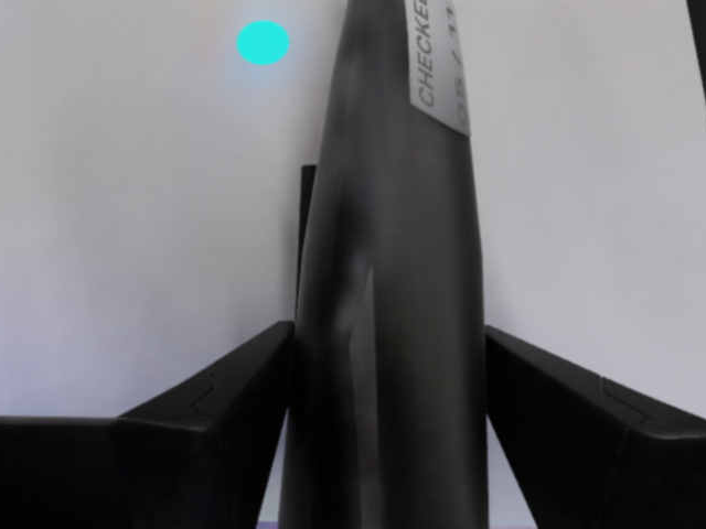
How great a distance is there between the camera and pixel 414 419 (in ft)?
0.27

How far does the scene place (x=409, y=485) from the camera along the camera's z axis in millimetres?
79

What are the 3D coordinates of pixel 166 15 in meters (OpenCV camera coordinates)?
(-0.085, -0.113, 0.179)

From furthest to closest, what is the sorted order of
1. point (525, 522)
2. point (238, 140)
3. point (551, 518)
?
point (238, 140) → point (525, 522) → point (551, 518)

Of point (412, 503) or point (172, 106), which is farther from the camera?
point (172, 106)

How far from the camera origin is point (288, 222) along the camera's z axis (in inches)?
6.34

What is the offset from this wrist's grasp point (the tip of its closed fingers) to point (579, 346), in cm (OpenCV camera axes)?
(8.1, 1.0, 4.6)

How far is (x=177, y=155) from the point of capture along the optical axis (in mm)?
165

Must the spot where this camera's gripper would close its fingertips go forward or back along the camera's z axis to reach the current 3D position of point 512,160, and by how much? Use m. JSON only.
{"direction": "forward", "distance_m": 0.061}

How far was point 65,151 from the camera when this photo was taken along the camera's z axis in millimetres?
164

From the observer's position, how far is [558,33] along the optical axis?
183 mm

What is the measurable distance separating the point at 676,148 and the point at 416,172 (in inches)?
5.99

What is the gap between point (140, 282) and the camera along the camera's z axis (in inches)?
6.06

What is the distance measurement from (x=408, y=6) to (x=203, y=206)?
10.6 centimetres

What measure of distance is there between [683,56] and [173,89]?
227 mm

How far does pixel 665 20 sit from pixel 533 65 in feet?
0.22

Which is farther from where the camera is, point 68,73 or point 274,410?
point 68,73

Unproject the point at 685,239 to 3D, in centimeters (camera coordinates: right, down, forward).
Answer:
(13.4, -1.0, 16.5)

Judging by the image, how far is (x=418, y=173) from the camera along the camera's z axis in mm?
89

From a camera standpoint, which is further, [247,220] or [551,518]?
[247,220]

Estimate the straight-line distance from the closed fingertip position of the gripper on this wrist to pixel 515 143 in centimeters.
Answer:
11.5

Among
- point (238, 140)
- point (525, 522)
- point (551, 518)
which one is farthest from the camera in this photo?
point (238, 140)

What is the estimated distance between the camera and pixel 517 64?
17.9cm

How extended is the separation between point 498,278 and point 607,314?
0.04 metres

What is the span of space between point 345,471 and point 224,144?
5.46 inches

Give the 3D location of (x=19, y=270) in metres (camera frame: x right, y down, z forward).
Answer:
(-0.132, 0.002, 0.153)

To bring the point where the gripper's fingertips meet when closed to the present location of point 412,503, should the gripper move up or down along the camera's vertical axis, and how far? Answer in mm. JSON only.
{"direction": "down", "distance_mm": 26}
